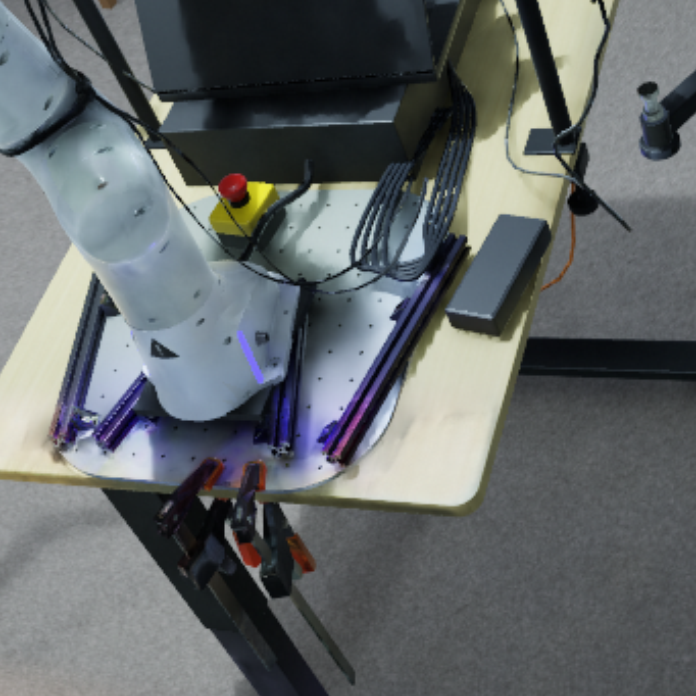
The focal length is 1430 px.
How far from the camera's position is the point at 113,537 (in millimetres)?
3082

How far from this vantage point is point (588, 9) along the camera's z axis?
1.96 m

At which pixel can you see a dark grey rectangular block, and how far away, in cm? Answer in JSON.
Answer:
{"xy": [484, 309], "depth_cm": 161.3}

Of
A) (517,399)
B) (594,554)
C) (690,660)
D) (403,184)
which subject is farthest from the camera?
(517,399)

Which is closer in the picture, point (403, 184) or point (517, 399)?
point (403, 184)

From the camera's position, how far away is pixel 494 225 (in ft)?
5.56

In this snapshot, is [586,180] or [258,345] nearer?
[258,345]

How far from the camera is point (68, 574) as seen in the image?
3.06m

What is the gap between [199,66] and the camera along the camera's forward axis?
6.208 ft

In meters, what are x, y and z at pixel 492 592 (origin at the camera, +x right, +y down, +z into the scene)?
(0.268, 0.453, 2.686)

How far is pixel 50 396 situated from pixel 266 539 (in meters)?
0.38

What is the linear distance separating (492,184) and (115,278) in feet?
1.78

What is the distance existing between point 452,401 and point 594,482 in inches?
49.38

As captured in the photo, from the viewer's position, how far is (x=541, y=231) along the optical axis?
166.7cm

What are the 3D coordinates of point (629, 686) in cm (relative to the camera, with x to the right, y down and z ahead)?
(47.9, 57.5, 247.8)

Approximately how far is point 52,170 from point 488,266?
52.9 centimetres

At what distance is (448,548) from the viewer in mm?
2784

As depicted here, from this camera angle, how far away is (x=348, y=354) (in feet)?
5.49
